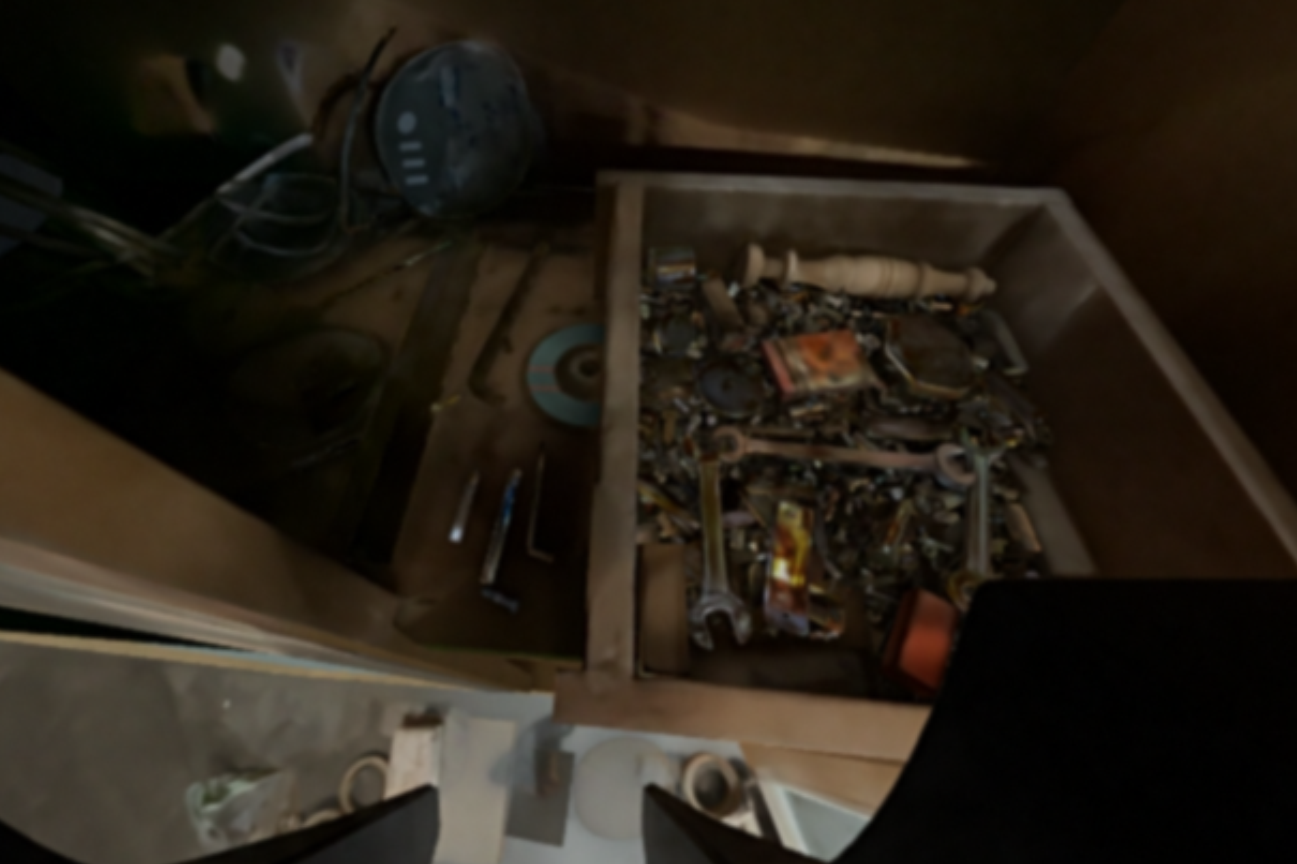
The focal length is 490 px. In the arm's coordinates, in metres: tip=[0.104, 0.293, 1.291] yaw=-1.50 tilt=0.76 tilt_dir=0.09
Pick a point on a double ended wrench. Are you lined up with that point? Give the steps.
Double ended wrench: at (952, 586)
Going straight down, the gripper lands at: (588, 718)
Gap right in the image ≈ 0.202 m
Gap up in the image ≈ 0.072 m
Image right, in the arm's axes = (cos(yaw), sin(yaw)) = (cos(-1.50), sin(-1.50)) = (0.071, -0.997)
Image up, in the arm's axes = (-sin(yaw), cos(yaw)) = (0.997, 0.071)
Move = gap right × image right + gap up × image up = 0.202 × (0.071, -0.997) + 0.072 × (0.997, 0.071) = (0.086, -0.196) m
New position = tip + move = (0.104, 0.293) + (0.086, -0.196) = (0.190, 0.097) m
Distance to move = √(0.086² + (-0.196)²) = 0.214 m
Lined up (within 0.02 m)? 0.214 ≥ 0.02, so no
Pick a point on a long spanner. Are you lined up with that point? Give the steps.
Long spanner: at (892, 462)
Going straight down, the gripper lands at: (588, 718)
Gap right in the image ≈ 0.191 m
Gap up in the image ≈ 0.141 m
Image right, in the arm's axes = (cos(yaw), sin(yaw)) = (cos(-1.50), sin(-1.50)) = (0.071, -0.997)
Image up, in the arm's axes = (-sin(yaw), cos(yaw)) = (0.997, 0.071)
Move = gap right × image right + gap up × image up = 0.191 × (0.071, -0.997) + 0.141 × (0.997, 0.071) = (0.154, -0.180) m
New position = tip + move = (0.104, 0.293) + (0.154, -0.180) = (0.258, 0.113) m
Distance to move = √(0.154² + (-0.180)²) = 0.237 m
Lined up (within 0.02 m)? 0.237 ≥ 0.02, so no
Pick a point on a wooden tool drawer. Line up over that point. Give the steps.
Wooden tool drawer: at (1130, 380)
Going straight down, the gripper lands at: (588, 718)
Gap right in the image ≈ 0.301 m
Gap up in the image ≈ 0.165 m
Image right, in the arm's axes = (cos(yaw), sin(yaw)) = (cos(-1.50), sin(-1.50)) = (0.071, -0.997)
Image up, in the arm's axes = (-sin(yaw), cos(yaw)) = (0.997, 0.071)
Move = gap right × image right + gap up × image up = 0.301 × (0.071, -0.997) + 0.165 × (0.997, 0.071) = (0.186, -0.288) m
New position = tip + move = (0.104, 0.293) + (0.186, -0.288) = (0.290, 0.005) m
Distance to move = √(0.186² + (-0.288)²) = 0.343 m
Lined up already (within 0.02 m)? 0.343 ≥ 0.02, so no
